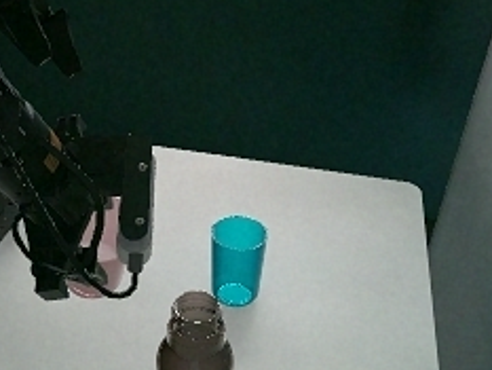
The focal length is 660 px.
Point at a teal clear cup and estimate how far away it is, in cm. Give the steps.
Pixel: (243, 235)
Edges: (239, 216), (239, 306)
Span in the image = 306 - 216 = 90 px
Actual span ≈ 11.3 cm
Depth = focal length × actual span / span in the image = 660 × 11.3 / 90 = 82.9 cm
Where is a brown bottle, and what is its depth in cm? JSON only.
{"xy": [188, 343], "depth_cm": 51.4}
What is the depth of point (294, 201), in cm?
104.9
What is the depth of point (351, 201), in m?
1.056
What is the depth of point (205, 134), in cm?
241.4
